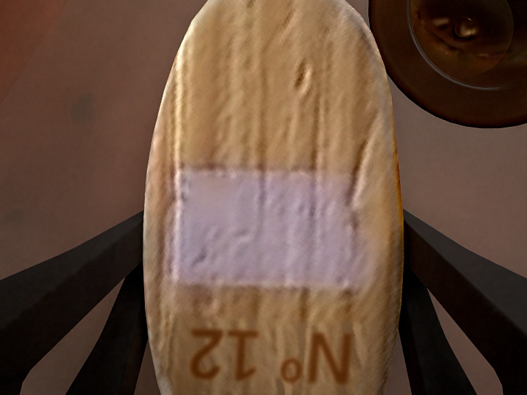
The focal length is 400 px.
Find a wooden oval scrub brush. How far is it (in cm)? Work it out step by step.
Pixel: (263, 98)
Edges: (145, 184), (400, 184)
Span in pixels = 400 - 145 = 255 px
Physical span ≈ 6.0 cm
Depth = focal length · physical span / span in pixels = 400 · 6.0 / 255 = 9.4 cm
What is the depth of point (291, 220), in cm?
9.3
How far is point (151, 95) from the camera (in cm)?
14.2
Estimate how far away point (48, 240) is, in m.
0.146
